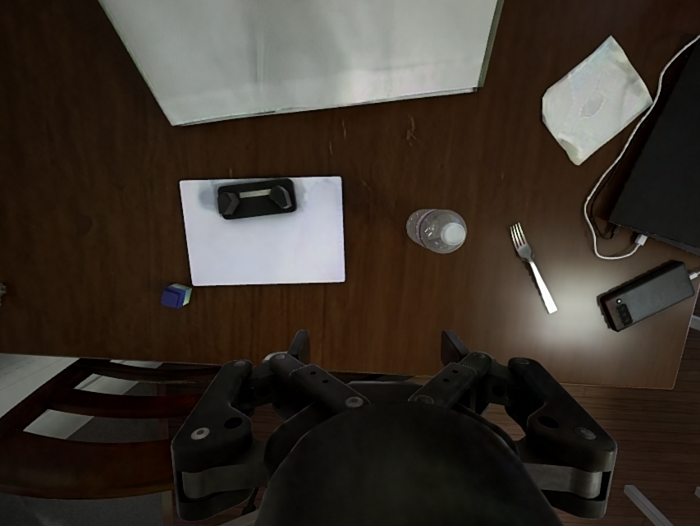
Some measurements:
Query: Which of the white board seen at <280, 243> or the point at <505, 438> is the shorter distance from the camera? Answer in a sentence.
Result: That would be the point at <505, 438>.
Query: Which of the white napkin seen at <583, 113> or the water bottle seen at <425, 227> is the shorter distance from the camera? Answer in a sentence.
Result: That would be the water bottle.
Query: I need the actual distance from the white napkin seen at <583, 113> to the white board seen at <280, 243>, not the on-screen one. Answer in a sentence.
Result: It's about 0.604m.
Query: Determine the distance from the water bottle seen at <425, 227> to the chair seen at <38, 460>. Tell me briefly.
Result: 0.731m or so.
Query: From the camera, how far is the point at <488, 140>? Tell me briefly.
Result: 0.538m or so.
